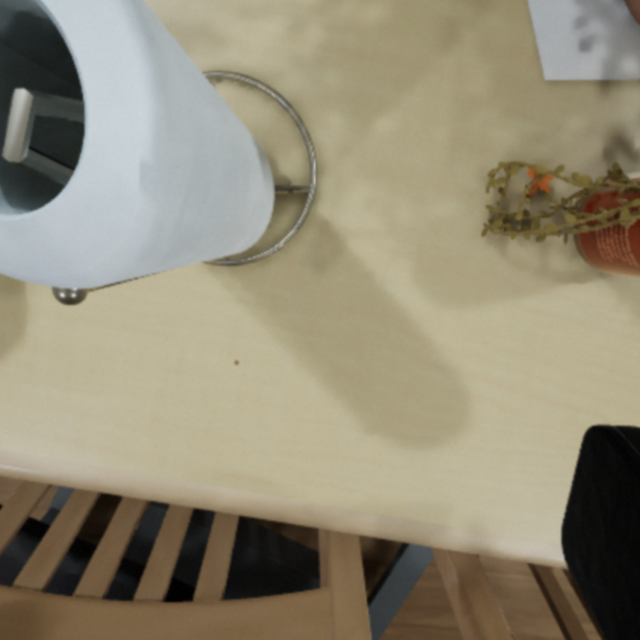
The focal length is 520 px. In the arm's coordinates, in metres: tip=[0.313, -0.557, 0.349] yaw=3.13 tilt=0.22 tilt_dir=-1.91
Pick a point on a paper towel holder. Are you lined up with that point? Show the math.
Paper towel holder: pixel (15, 132)
Where the gripper would land: (288, 270)
Gap right in the image ≈ -0.053 m
Gap up in the image ≈ 0.051 m
Image right, in the arm's axes = (cos(yaw), sin(yaw)) = (cos(3.13), sin(3.13)) = (-1.000, 0.012)
Image up, in the arm's axes = (-sin(yaw), cos(yaw)) = (-0.012, -1.000)
Move = gap right × image right + gap up × image up = -0.053 × (-1.000, 0.012) + 0.051 × (-0.012, -1.000) = (0.052, -0.052) m
Goal = tip + move = (0.313, -0.557) + (0.052, -0.052) = (0.365, -0.609) m
Distance to move = √(0.052² + (-0.052)²) = 0.074 m
Lined up (within 0.02 m)? 0.074 ≥ 0.02, so no
